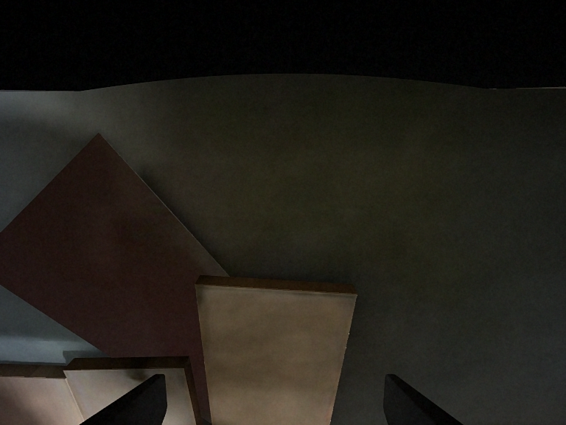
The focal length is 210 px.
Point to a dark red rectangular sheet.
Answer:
[102, 230]

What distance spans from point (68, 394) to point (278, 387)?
9.0cm

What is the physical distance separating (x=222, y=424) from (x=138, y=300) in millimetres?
71

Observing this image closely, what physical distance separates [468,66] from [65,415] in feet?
0.567

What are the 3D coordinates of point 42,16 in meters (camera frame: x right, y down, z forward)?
(-0.024, -0.019, 0.021)

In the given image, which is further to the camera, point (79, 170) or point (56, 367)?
point (56, 367)

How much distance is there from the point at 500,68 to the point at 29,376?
162 mm

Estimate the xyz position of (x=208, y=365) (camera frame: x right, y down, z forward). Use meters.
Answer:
(-0.029, 0.059, 0.082)

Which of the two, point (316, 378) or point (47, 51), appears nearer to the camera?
point (47, 51)

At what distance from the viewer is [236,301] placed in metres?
0.071

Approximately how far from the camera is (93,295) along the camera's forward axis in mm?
76

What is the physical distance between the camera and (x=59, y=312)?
79 mm

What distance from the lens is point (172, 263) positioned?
0.072m

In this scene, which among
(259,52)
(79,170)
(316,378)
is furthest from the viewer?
(316,378)

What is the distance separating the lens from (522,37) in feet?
0.062

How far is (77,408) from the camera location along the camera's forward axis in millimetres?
94

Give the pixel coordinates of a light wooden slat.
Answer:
[304, 347]

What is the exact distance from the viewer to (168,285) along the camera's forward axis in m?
0.075

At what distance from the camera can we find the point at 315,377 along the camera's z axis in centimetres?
8.4
